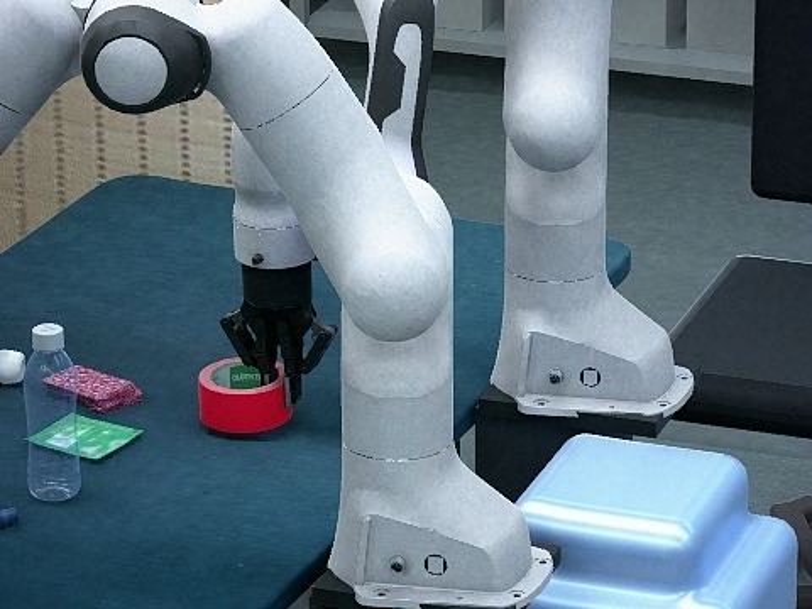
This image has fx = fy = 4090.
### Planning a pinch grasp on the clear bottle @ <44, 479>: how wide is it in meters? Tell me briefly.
Roughly 0.05 meters.

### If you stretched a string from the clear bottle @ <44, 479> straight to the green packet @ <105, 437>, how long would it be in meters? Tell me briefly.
approx 0.16 meters

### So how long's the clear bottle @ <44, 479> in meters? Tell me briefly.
About 0.16 meters, I think.

